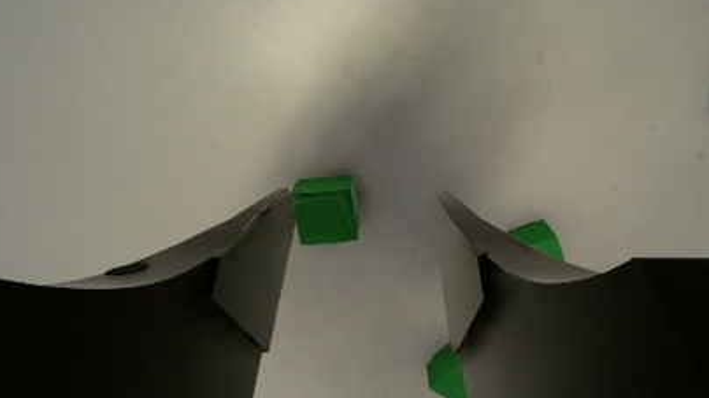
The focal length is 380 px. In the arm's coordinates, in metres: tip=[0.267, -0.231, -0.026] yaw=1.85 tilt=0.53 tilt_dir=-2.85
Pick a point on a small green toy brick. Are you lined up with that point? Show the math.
Small green toy brick: at (320, 195)
Spot straight below the gripper: (365, 134)
Error right in the image: about -0.023 m
Error up in the image: about -0.027 m
Image right, in the arm's axes = (cos(yaw), sin(yaw)) = (cos(1.85), sin(1.85)) = (-0.276, 0.961)
Image up, in the arm's axes = (-sin(yaw), cos(yaw)) = (-0.961, -0.276)
Move = error right * image right + error up * image up = -0.023 * (-0.276, 0.961) + (-0.027) * (-0.961, -0.276) = (0.032, -0.015) m
Goal = tip + move = (0.267, -0.231) + (0.032, -0.015) = (0.299, -0.246) m
Distance to move = sqrt(0.032^2 + (-0.015)^2) = 0.035 m
Lined up (within 0.02 m)? 0.035 >= 0.02, so no
